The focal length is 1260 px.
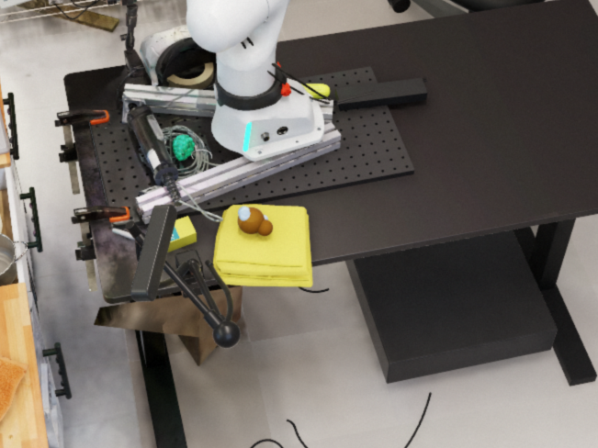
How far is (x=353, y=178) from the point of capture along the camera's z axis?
2503mm

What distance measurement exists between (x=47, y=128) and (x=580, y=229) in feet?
4.94

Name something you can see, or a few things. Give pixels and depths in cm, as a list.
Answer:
- black cylinder (147, 137): 248.4 cm
- brown plush toy (255, 221): 236.3 cm

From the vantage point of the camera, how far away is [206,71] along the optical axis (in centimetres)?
266.6

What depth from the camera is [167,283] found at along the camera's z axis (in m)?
2.23

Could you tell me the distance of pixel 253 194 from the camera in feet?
8.11

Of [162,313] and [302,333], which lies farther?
[302,333]

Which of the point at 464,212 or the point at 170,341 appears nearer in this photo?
the point at 464,212

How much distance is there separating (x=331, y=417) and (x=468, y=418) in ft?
1.07

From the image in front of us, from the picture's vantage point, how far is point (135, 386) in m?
3.04

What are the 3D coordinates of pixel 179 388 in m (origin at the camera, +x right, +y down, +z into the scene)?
(-0.287, 0.397, 3.043)

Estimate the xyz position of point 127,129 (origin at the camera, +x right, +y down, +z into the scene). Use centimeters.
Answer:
(-35.0, -19.2, 257.0)

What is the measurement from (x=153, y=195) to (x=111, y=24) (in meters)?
1.53

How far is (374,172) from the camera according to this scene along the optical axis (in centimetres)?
251.5

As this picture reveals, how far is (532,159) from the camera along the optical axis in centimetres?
256.4

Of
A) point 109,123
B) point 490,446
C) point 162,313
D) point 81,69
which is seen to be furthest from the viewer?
point 81,69

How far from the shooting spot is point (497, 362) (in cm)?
310.8

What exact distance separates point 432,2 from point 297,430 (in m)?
1.43
